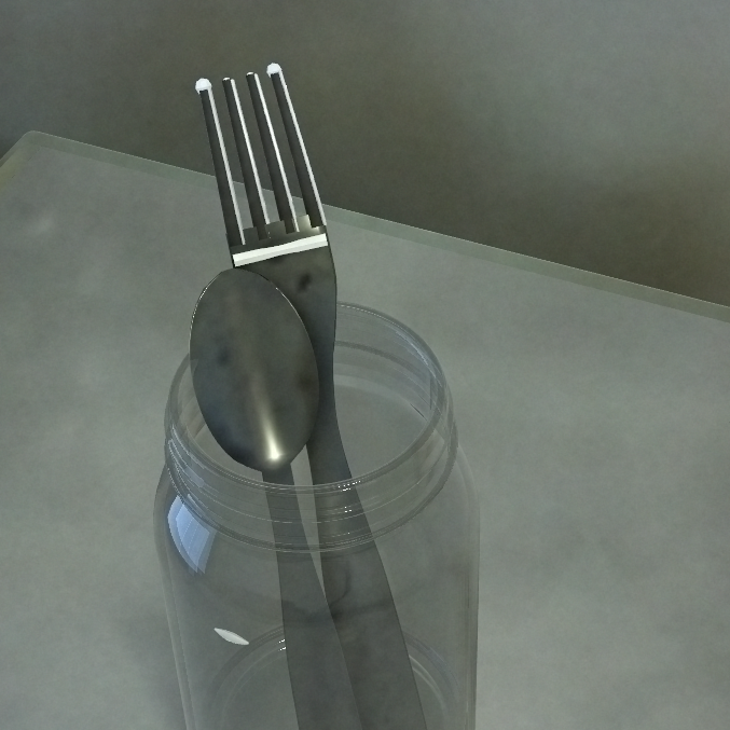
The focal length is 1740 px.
Euclidean the surface at (563, 285)–the silver fork at pixel (307, 278) (mm): 235
distance camera to the silver spoon at pixel (257, 335) (mm): 415
real distance the silver spoon at pixel (257, 335) to the surface at (691, 340) (mm): 238
the surface at (38, 547) depth value (mm): 548
the silver fork at pixel (307, 278) range from camera (mm): 413
